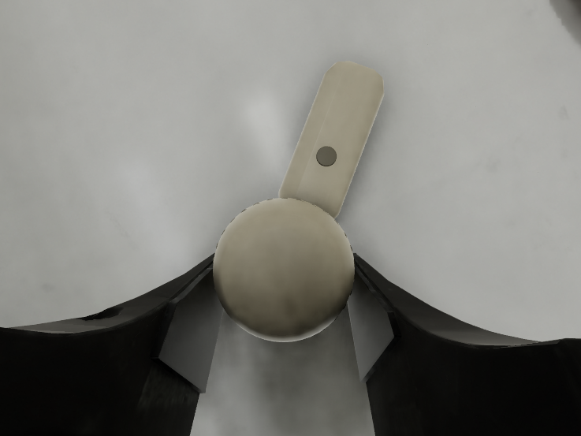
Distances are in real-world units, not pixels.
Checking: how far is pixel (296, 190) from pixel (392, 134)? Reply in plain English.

Approximately 7cm.

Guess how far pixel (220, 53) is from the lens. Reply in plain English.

Depth: 16cm.

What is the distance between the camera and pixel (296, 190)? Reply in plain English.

Roughly 13cm.

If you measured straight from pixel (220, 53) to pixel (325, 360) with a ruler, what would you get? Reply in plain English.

Roughly 18cm.

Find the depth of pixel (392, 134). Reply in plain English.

16cm, roughly.

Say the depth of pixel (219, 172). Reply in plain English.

About 16cm.

